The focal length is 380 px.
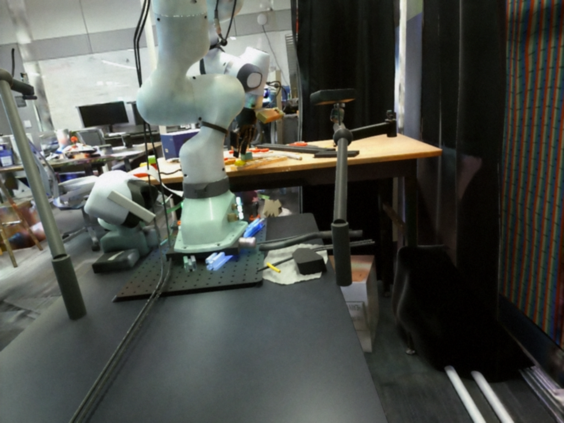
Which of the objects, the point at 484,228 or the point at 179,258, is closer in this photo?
the point at 179,258

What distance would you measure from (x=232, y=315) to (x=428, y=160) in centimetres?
133.4

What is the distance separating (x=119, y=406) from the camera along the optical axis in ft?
1.625

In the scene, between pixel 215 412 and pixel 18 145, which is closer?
pixel 215 412

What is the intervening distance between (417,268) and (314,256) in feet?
2.445

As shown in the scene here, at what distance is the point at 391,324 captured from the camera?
5.931 ft

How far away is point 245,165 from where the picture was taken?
1.325 meters

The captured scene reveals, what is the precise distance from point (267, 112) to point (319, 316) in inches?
30.22

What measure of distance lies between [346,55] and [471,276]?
115.7 centimetres

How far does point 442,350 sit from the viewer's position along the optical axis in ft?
4.601

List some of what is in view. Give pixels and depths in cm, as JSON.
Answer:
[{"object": "black box", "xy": [313, 260], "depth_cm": 78.4}]

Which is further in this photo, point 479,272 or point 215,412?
point 479,272

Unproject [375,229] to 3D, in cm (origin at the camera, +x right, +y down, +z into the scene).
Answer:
(51.6, 10.2, 209.4)

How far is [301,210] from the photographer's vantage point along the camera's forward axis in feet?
6.704

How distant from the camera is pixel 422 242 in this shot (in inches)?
73.35

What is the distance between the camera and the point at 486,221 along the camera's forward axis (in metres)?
1.366

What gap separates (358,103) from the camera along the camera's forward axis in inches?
73.90

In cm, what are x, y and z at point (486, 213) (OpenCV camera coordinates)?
(73.2, 0.7, 135.8)
